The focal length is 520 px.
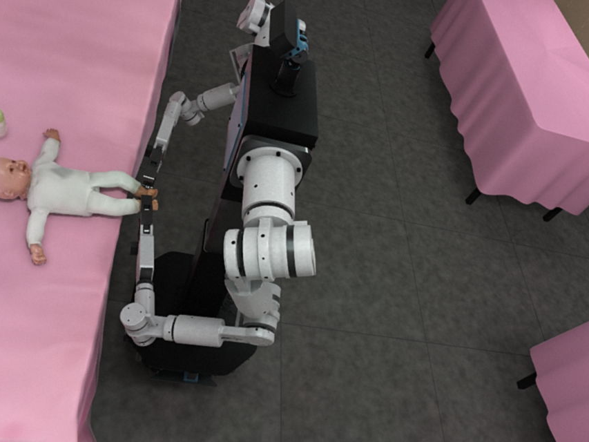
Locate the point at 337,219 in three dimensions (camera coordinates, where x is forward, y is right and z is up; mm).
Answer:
(3027, 251, 10)

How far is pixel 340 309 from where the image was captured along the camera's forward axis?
2.659 metres

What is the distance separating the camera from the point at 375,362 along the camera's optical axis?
8.343 ft

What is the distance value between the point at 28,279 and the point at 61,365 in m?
0.275

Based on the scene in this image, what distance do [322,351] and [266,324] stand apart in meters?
1.242

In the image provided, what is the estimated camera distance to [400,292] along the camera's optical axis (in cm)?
285.6

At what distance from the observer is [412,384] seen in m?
2.538

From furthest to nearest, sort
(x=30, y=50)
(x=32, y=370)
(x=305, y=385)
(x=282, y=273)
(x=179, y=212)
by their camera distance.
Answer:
(x=179, y=212) > (x=305, y=385) > (x=30, y=50) > (x=32, y=370) > (x=282, y=273)

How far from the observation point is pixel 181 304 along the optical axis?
2025 mm

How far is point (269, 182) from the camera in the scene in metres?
1.096

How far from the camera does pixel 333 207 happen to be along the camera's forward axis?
307.4cm

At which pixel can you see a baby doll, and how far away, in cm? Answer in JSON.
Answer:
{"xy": [62, 190], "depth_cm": 156.0}

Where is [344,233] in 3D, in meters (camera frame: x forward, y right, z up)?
(2.982, 0.291, -0.069)

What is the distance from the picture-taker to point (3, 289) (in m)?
1.407

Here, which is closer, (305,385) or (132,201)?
(132,201)

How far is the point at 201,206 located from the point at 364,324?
1.056m

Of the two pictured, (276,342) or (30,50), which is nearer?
(30,50)

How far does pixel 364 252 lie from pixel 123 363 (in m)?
1.425
